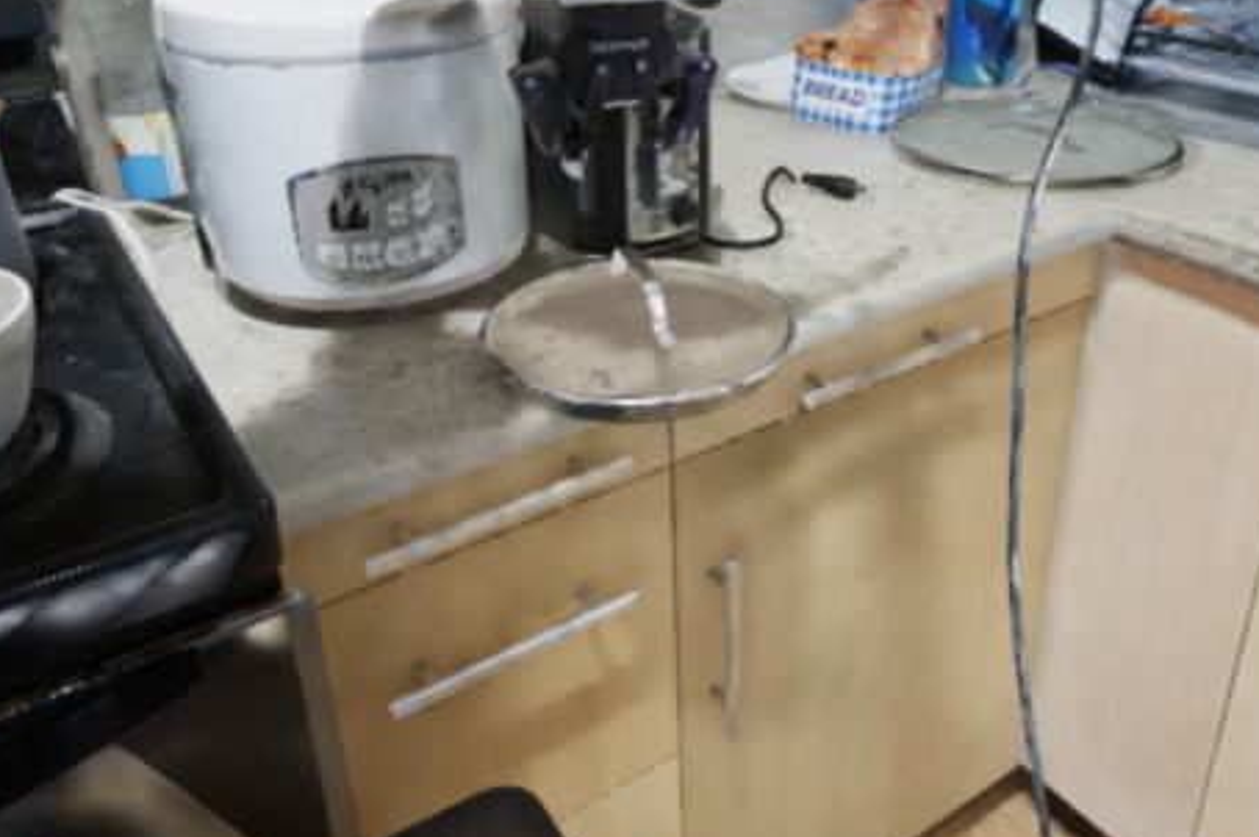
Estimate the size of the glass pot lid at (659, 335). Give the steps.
Physical span ~ 22.5 cm
Edge pixels: (480, 335), (795, 335)
Apparent span = 795 - 480 = 315 px
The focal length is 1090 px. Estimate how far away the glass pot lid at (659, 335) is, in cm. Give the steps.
Depth = focal length * physical span / apparent span = 1090 * 22.5 / 315 = 77.9 cm
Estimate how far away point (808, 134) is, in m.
1.271
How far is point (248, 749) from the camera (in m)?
0.569
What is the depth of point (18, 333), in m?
0.547
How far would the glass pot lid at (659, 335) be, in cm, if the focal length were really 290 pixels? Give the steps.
Depth = focal length * physical span / apparent span = 290 * 22.5 / 315 = 20.7 cm
